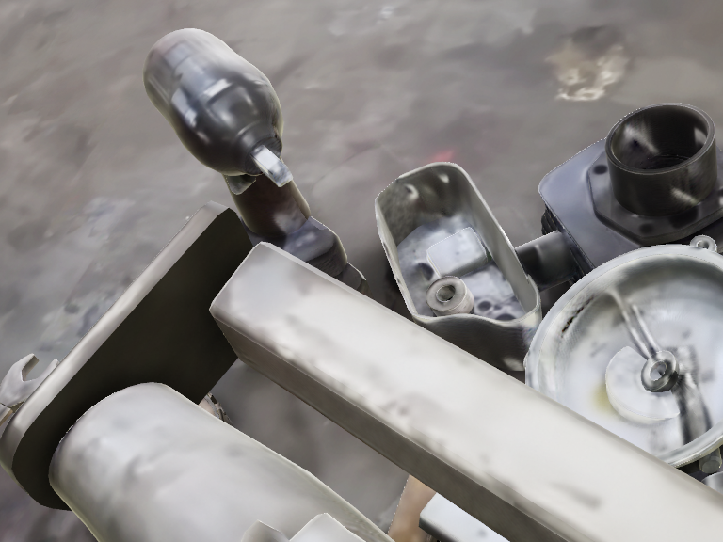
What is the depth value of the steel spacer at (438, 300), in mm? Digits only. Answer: 807
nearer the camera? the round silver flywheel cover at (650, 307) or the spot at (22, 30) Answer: round silver flywheel cover at (650, 307)
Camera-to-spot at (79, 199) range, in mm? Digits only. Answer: 1060
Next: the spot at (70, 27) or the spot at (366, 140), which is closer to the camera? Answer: spot at (366, 140)
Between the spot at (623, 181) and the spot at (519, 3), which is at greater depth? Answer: spot at (519, 3)
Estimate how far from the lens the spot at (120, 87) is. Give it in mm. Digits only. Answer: 1167
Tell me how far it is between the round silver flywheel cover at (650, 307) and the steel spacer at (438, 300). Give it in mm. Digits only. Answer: 193
